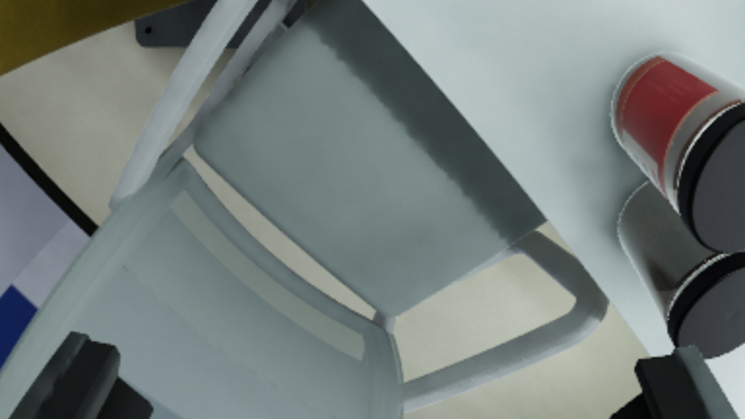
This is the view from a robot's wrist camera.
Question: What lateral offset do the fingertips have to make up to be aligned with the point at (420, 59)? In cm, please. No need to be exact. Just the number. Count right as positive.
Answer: +1

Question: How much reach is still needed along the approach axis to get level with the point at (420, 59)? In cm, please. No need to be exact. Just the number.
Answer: 23

